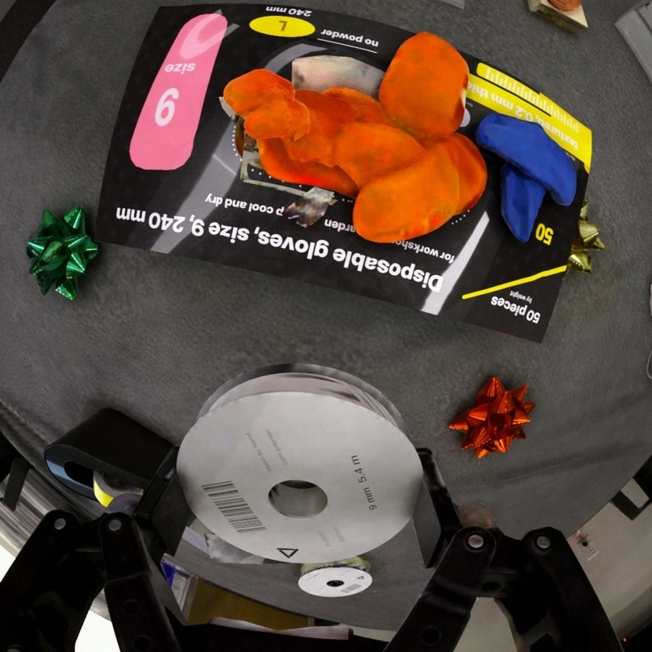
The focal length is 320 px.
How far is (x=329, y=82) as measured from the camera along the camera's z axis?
0.105 metres

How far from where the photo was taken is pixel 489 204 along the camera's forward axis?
12.3cm

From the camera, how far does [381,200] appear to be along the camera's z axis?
110 millimetres

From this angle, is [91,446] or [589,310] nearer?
[91,446]

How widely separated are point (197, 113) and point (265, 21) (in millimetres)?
53

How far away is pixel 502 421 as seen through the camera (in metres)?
0.218

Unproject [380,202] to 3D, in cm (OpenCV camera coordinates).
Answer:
(2.0, -4.5, 11.0)

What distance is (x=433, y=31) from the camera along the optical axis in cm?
13.9

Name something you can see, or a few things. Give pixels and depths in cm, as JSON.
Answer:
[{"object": "white ribbon spool", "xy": [376, 479], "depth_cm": 9.0}, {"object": "green bow", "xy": [48, 261], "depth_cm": 14.8}, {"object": "red bow", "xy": [488, 424], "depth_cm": 21.4}, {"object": "black glove box", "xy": [384, 184], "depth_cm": 10.9}]

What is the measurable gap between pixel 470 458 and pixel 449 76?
0.274 meters

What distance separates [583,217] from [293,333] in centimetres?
21.6

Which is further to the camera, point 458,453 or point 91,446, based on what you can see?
point 458,453

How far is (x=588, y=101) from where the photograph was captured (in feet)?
0.486

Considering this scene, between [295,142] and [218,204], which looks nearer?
[295,142]

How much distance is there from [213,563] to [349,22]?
1.589ft

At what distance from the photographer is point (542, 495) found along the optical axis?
0.275m

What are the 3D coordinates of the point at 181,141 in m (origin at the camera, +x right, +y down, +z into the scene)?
(-0.063, -0.080, 0.112)

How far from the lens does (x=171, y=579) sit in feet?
3.434
